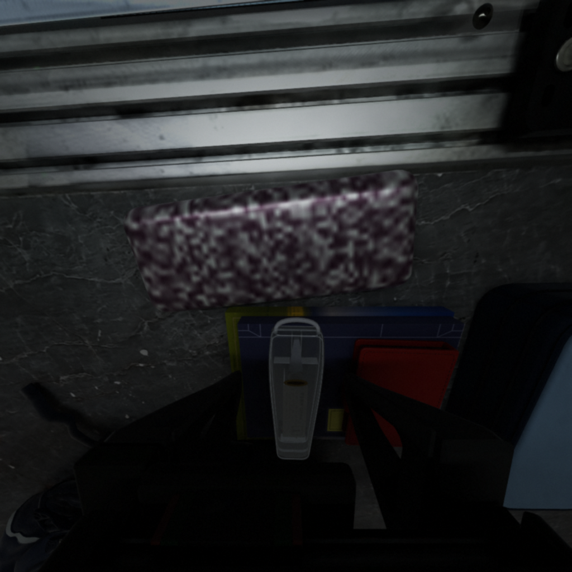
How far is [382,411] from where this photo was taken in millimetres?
82

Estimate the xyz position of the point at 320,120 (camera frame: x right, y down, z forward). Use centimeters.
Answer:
(2.5, -11.7, 13.2)

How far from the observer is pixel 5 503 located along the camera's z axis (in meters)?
0.28

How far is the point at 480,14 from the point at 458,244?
0.452 ft

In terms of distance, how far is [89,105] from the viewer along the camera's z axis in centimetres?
13.2

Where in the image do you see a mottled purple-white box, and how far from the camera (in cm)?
(198, 261), 12.7 cm

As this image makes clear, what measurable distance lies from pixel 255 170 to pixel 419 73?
125 millimetres

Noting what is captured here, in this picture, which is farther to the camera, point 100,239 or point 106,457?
point 100,239

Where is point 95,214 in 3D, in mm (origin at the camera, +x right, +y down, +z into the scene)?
(-157, -59, 154)

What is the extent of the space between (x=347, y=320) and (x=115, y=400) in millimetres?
272

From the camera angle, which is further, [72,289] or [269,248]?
[72,289]

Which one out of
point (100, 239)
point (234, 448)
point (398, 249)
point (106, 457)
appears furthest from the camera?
point (234, 448)

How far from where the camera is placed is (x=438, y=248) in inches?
6.21

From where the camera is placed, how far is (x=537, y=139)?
0.14m

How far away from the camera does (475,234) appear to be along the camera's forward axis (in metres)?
0.15

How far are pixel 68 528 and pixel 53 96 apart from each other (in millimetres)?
399

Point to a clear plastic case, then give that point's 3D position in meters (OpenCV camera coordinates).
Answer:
(296, 353), at (0.008, 0.050, 0.138)

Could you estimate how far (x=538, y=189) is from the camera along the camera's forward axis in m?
0.14

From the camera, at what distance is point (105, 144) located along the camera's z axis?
13.8 centimetres
